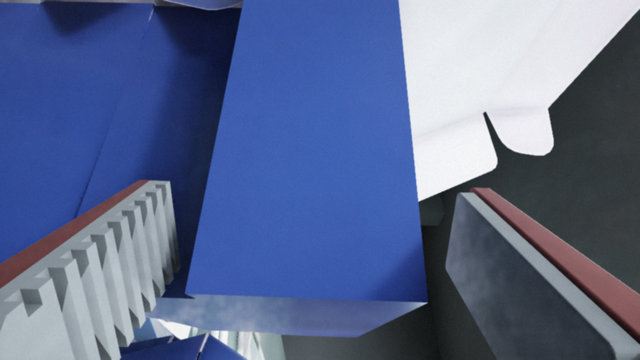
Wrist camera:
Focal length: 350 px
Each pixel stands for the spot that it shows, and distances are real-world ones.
The straight-line distance between the point at 468,145 and the point at 249,102 is 19.4 centimeters.
As the crow flies, the point at 278,200 to the point at 391,102 is 3.4 centimeters.
The range from the camera to the point at 140,67 is 11.6 centimeters.
Measured from the camera, the closer of the point at 219,40 and the point at 327,52 is the point at 327,52.
The distance from the point at 140,67 to the point at 219,40 is 2.7 centimeters.
The picture puts the point at 391,102 at a depth of 7.9 centimeters.
The camera is separated from the point at 468,145 by 23.4 centimeters.
The distance from the camera to the point at 249,102 is 7.9 centimeters.
